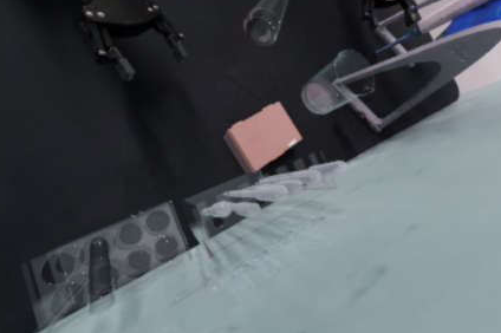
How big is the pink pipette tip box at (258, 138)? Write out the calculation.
Physical span ≈ 12.3 cm
Endpoints: (234, 154), (290, 119)
Apparent span = √((290 − 234)² + (154 − 119)²) = 66 px
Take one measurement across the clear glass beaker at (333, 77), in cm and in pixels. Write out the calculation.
Physical span ≈ 8.2 cm
Endpoints: (327, 64), (346, 102)
Apparent span = √((346 − 327)² + (102 − 64)²) = 42 px
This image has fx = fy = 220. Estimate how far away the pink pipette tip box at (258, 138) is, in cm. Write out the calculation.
Distance = focal length × physical span ÷ apparent span = 220 × 12.3 ÷ 66 = 41.0 cm
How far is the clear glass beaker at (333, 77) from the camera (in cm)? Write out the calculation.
Distance = focal length × physical span ÷ apparent span = 220 × 8.2 ÷ 42 = 43.0 cm
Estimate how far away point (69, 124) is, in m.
0.336
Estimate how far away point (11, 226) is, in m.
0.287
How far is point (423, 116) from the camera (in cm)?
63.6
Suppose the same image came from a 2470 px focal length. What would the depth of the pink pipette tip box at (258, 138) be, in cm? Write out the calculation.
Distance = focal length × physical span ÷ apparent span = 2470 × 12.3 ÷ 66 = 460.3 cm
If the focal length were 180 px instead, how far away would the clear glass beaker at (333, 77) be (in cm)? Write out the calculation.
Distance = focal length × physical span ÷ apparent span = 180 × 8.2 ÷ 42 = 35.1 cm
